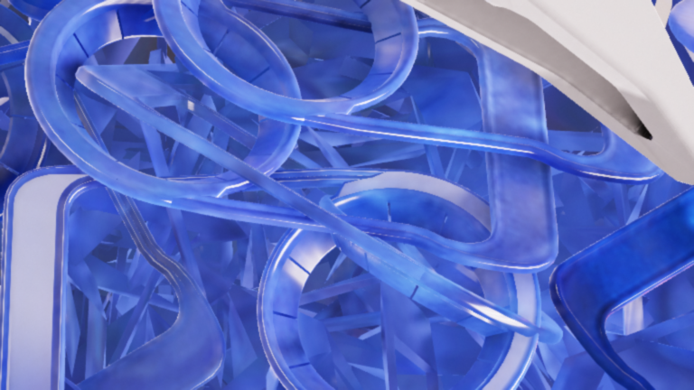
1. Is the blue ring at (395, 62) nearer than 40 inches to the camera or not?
yes
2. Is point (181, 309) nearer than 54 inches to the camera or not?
yes
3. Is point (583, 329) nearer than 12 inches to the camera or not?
no
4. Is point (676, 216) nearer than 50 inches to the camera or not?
yes
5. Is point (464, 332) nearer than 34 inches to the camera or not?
yes
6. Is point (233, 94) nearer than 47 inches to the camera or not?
yes
